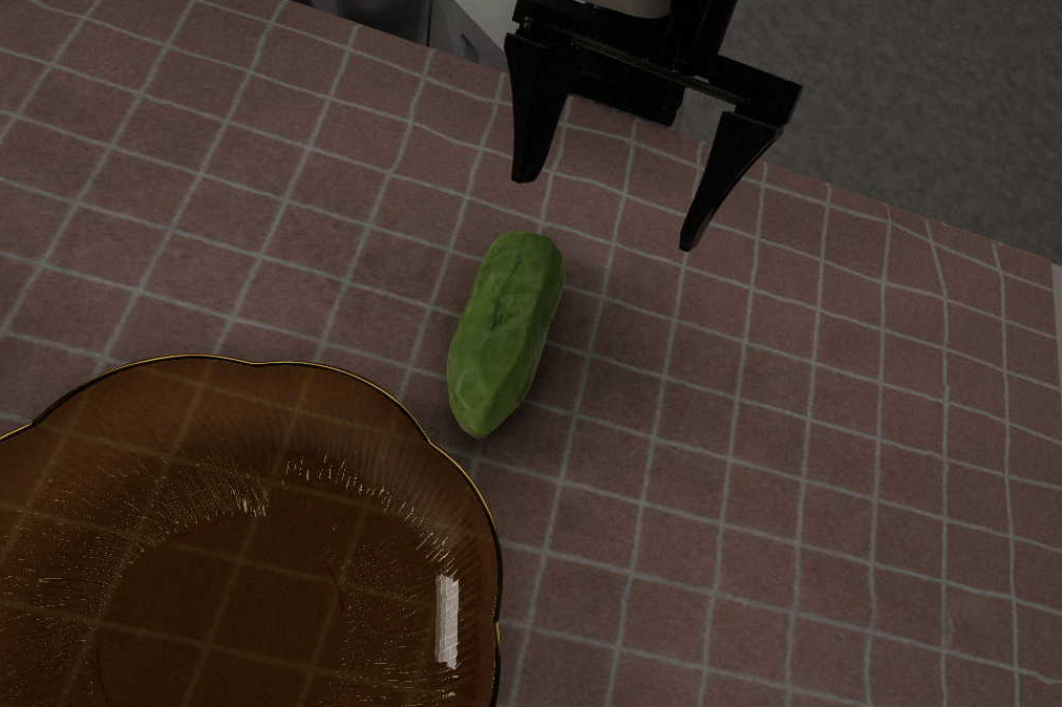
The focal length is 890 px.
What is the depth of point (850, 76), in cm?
180.3
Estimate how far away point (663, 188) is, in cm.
59.0
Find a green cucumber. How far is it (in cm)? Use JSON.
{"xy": [496, 325], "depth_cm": 46.6}
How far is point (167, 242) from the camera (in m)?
0.479
